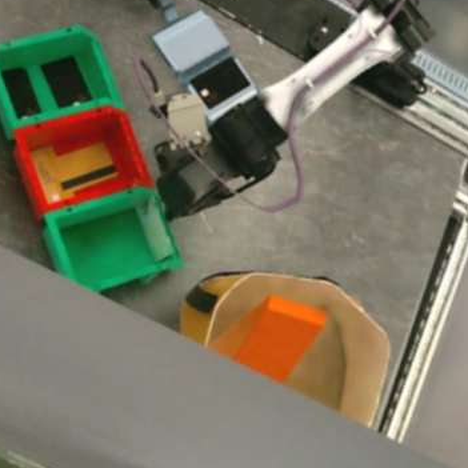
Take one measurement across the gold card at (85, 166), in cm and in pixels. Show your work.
Physical size: about 8.5 cm
Opposite edges: (57, 176), (111, 158)
Size in the image = sqrt((111 - 57)^2 + (176 - 158)^2) = 57 px
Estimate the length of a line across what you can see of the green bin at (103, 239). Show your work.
Physical size: about 17.3 cm
Opposite edges: (52, 260), (169, 226)
Size in the image = sqrt((169 - 52)^2 + (260 - 226)^2) = 122 px
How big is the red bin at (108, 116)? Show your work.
Physical size: about 17.3 cm
Opposite edges: (21, 175), (138, 144)
Size in the image = sqrt((138 - 21)^2 + (175 - 144)^2) = 121 px
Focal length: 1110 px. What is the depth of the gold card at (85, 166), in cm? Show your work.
Depth = focal length * physical size / size in the image = 1110 * 8.5 / 57 = 165.5 cm
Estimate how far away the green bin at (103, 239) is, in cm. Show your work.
Depth = focal length * physical size / size in the image = 1110 * 17.3 / 122 = 157.4 cm
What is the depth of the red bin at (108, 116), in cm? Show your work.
Depth = focal length * physical size / size in the image = 1110 * 17.3 / 121 = 158.7 cm
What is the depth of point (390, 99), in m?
1.79
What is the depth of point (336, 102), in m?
1.76
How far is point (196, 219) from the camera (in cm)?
163.0
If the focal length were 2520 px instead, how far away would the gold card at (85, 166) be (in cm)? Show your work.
Depth = focal length * physical size / size in the image = 2520 * 8.5 / 57 = 375.8 cm
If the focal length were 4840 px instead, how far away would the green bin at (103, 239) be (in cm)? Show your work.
Depth = focal length * physical size / size in the image = 4840 * 17.3 / 122 = 686.3 cm
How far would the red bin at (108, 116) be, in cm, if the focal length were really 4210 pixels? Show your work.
Depth = focal length * physical size / size in the image = 4210 * 17.3 / 121 = 601.9 cm
